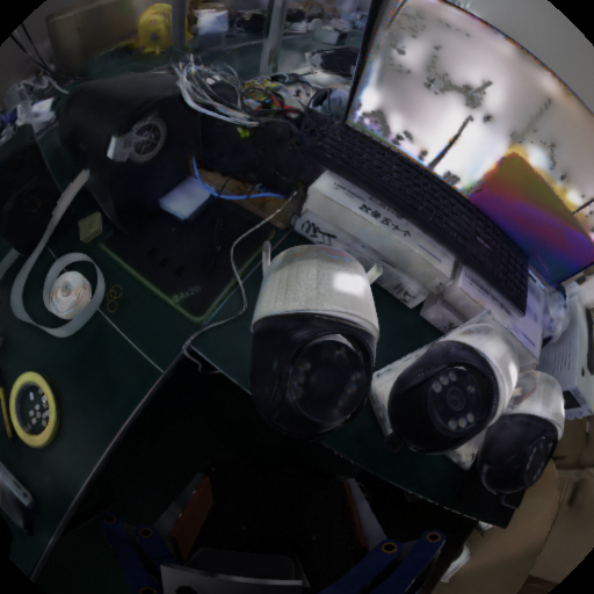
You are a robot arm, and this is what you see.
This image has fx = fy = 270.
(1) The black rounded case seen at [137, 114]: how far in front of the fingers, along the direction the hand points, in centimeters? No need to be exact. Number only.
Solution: 8
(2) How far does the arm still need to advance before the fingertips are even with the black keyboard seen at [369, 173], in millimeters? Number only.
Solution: 206
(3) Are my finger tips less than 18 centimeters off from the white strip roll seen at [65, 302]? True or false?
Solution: false
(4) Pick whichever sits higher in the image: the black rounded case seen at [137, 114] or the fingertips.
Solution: the black rounded case seen at [137, 114]
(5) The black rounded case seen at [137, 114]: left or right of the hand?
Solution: left
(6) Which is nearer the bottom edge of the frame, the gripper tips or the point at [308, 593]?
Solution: the point at [308, 593]
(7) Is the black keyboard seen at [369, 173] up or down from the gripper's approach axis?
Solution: up
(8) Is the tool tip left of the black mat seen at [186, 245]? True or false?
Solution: false
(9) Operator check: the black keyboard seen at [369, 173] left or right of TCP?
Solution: right
